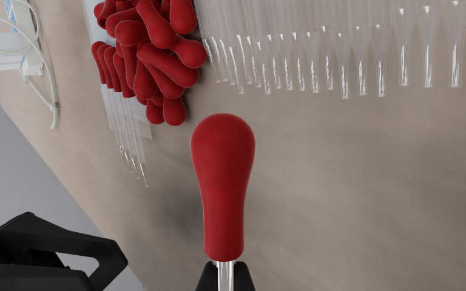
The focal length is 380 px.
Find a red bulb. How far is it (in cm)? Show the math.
Location: (172, 107)
Edges: (163, 110), (186, 110)
Apparent size = 186 − 163 = 23 px
True size ≈ 1.5 cm
Depth = focal length × true size ÷ apparent size = 380 × 1.5 ÷ 23 = 24.8 cm
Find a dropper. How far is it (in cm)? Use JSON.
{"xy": [233, 145], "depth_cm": 8.3}
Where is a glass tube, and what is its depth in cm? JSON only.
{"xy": [375, 8], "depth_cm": 12.3}
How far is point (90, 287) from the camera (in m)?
0.163
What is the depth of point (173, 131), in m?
0.281
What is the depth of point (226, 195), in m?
0.089
